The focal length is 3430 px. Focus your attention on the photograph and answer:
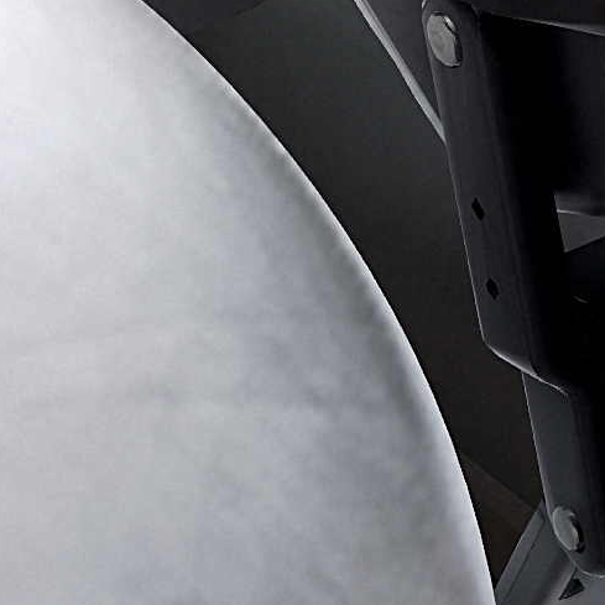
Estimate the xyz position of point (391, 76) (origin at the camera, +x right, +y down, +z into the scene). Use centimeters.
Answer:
(2.8, -7.0, 106.4)

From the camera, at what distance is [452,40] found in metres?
0.33

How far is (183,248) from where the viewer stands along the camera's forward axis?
1.099 feet

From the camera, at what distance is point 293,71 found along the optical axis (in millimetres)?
1122

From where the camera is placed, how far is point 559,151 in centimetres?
33.6

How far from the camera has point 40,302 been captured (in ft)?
1.05

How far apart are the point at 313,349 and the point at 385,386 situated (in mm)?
14

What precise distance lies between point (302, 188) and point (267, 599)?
0.06 meters

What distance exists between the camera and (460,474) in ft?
1.23

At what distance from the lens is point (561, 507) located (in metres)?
0.36

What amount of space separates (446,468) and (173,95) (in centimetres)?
4.9

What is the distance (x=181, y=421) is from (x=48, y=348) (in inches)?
0.58

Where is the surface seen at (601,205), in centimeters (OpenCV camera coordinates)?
(2.9, -0.9, 33.4)

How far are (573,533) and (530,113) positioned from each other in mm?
49

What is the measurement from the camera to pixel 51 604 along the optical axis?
0.31 metres

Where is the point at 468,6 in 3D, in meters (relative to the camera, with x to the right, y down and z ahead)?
(0.016, -0.028, 0.329)

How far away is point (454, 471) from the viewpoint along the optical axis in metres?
0.37
